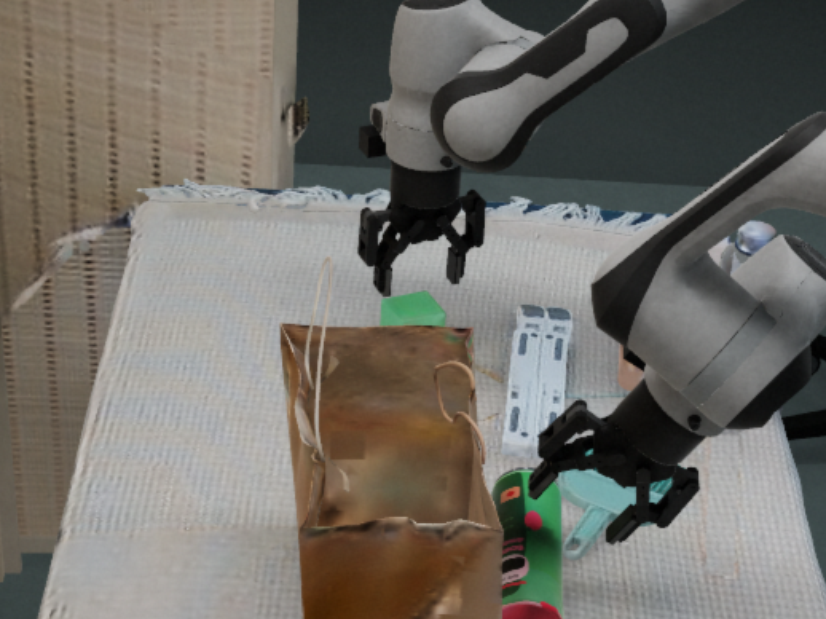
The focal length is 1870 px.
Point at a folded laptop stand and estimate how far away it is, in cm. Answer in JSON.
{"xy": [550, 366], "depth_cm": 206.3}
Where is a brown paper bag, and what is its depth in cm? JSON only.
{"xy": [373, 562], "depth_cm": 146.5}
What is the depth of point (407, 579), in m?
1.478
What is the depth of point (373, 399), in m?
1.728
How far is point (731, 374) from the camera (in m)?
1.454
